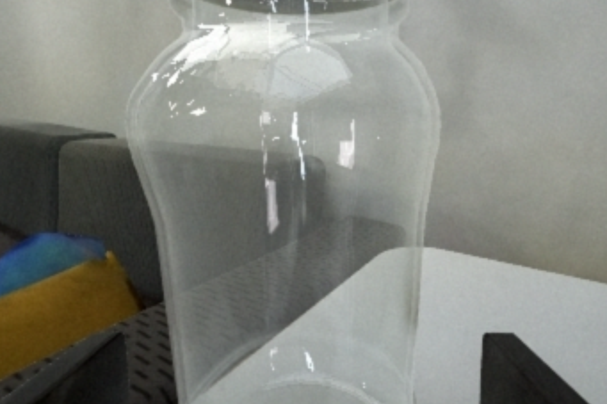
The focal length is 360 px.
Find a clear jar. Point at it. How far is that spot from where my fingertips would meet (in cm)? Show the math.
Where the fingertips would meet: at (306, 344), depth: about 10.0 cm
Clear jar: at (294, 346), depth: about 8.2 cm
Forward = object depth - fingertip depth = 8.2 - 10.0 = -1.8 cm
Right of the fingertips: about -0.2 cm
Down from the fingertips: about -0.6 cm
Straight-line distance = sqrt(forward^2 + right^2 + down^2) = sqrt((-1.8)^2 + (-0.2)^2 + (-0.6)^2) = 1.9 cm
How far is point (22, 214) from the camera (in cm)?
92.3
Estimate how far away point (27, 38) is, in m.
1.188
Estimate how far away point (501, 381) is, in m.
0.076
